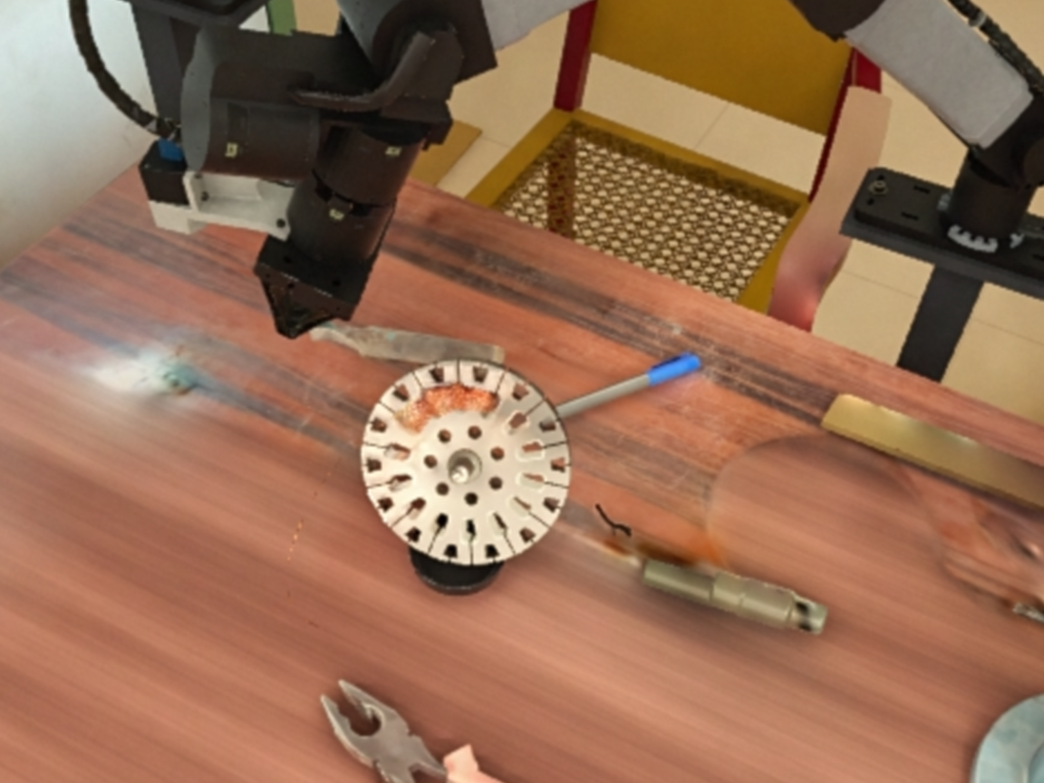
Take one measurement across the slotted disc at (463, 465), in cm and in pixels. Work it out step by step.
Physical size ≈ 13.0 cm
Edge pixels: (421, 550), (512, 368)
Size in pixels = √((512 - 421)² + (550 - 368)²) = 203 px
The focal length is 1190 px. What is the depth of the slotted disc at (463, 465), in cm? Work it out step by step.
Depth = focal length × physical size / size in pixels = 1190 × 13.0 / 203 = 76.2 cm
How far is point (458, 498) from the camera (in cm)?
73.0
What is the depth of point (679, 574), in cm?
74.5
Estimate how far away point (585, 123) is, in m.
1.537
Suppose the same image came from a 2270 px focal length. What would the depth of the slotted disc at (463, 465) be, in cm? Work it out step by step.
Depth = focal length × physical size / size in pixels = 2270 × 13.0 / 203 = 145.4 cm
